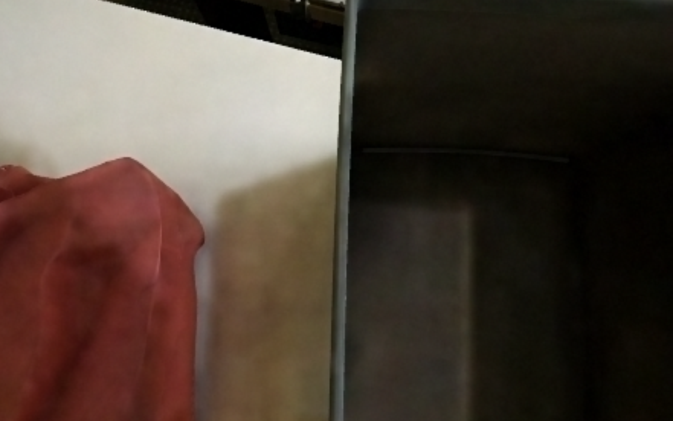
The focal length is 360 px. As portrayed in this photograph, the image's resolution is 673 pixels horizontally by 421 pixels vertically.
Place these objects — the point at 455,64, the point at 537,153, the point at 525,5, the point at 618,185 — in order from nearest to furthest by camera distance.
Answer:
the point at 525,5 → the point at 455,64 → the point at 618,185 → the point at 537,153

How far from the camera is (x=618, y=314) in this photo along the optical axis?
0.585ft

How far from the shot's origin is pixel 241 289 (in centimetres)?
21.6

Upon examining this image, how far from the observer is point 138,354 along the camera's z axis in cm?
15.4

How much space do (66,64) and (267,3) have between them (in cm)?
31.2

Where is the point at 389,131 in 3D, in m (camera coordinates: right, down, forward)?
(0.029, -0.043, 0.201)

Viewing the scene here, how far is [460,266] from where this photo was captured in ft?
0.695

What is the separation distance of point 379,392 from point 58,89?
0.280 metres

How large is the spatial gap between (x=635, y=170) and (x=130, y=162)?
234mm

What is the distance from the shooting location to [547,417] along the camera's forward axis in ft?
0.638

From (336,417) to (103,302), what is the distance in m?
0.132

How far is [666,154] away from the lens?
0.158 m

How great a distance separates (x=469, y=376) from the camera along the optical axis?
200mm

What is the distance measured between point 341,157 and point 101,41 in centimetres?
24.4

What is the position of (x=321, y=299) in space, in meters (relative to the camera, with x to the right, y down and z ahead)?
(-0.009, 0.054, 0.213)

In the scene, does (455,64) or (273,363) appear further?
(273,363)

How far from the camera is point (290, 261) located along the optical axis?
218 mm

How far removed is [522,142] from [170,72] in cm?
22.5

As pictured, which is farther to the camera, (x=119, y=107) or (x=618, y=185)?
(x=119, y=107)

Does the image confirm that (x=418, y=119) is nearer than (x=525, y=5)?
No

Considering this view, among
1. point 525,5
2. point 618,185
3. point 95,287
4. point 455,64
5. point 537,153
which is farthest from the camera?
point 537,153

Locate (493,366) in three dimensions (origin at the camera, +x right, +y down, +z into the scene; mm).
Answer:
(90, 90, 200)

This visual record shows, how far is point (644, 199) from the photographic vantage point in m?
0.168
